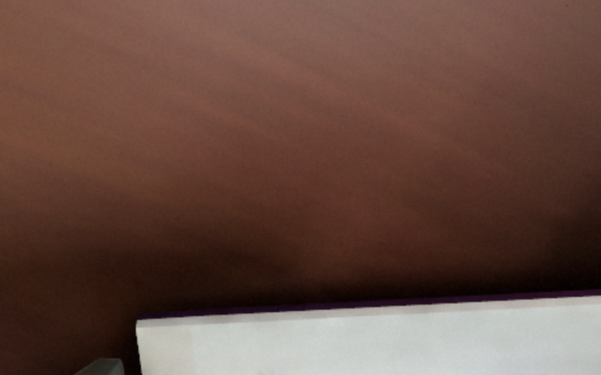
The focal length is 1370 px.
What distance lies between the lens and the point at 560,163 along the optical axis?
0.522 ft

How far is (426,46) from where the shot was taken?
151 millimetres

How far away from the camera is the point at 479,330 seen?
0.164m

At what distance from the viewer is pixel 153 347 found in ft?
0.542

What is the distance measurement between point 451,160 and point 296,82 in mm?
21

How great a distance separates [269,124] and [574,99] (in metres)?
0.035

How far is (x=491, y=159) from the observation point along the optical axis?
158 mm

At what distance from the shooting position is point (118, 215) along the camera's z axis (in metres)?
0.160

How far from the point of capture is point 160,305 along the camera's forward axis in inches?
6.54

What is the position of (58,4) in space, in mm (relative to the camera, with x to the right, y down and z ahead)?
(-25, -19, 147)

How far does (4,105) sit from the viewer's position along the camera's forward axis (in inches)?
5.99

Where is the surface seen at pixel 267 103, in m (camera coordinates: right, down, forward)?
(-0.004, -0.009, 0.154)

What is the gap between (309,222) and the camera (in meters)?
0.161

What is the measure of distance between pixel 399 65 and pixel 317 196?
0.019 m

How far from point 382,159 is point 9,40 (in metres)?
0.043

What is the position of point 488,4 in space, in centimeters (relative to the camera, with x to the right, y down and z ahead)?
(2.1, -2.0, 14.9)
